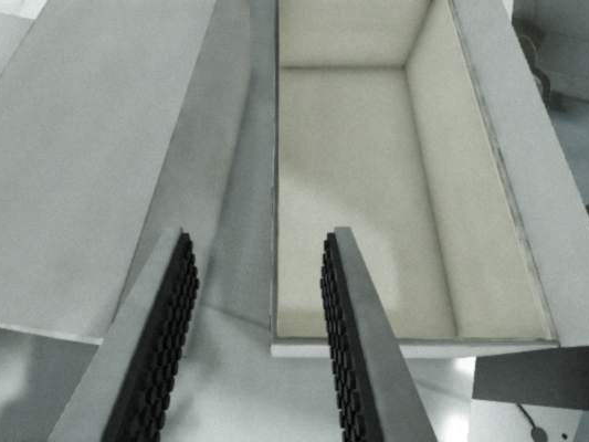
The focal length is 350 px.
From where the camera is, is point (197,67) the more distant one compared to point (316,318)?
Answer:
No
Estimate the true distance between point (498,105) and point (391,141). I need it in mm. Leave out the unit.
Answer:
101
What's the depth to point (498,105) (mm)? Leave out the unit.
Answer:
198
Estimate how far from the lens point (105,41) is. I need it in mm. Leave out the unit.
Answer:
162
